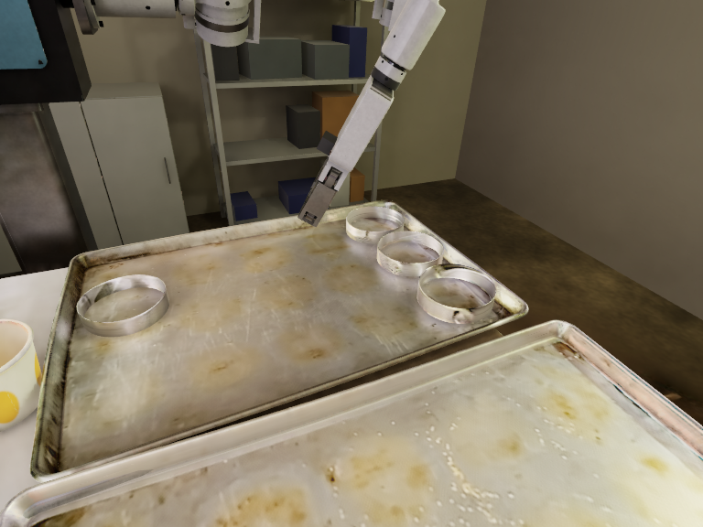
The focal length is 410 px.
Measured from the camera, the spot at pixel (x=623, y=425) is 454 millimeters away.
Measured from the camera, the baking sheet @ (x=52, y=503) is 368 millimeters away.
Measured from the camera, the ring mold @ (x=119, y=331) is 587 millimeters away.
Measured from the camera, the spot at pixel (x=566, y=398) is 483 millimeters away.
Measured from the camera, the spot at pixel (x=5, y=140) is 713 millimeters away.
